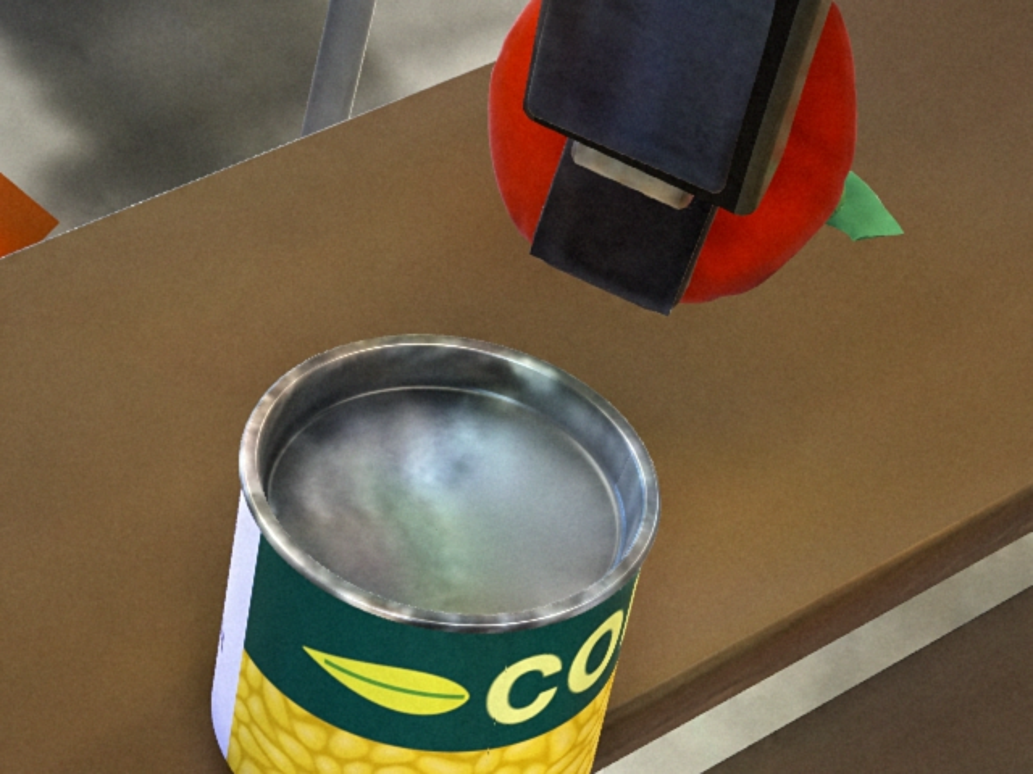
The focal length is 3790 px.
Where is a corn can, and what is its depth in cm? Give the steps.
Position in the image: (451, 524)
Edges: (234, 542), (635, 587)
Span in the image = sqrt((635 - 234)^2 + (587 - 542)^2) = 404 px
Real span ≈ 6.2 cm
Depth = focal length * real span / span in the image = 3790 * 6.2 / 404 = 58.2 cm
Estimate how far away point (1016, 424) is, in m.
0.703
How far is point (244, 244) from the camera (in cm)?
70.8
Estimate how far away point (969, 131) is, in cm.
77.0
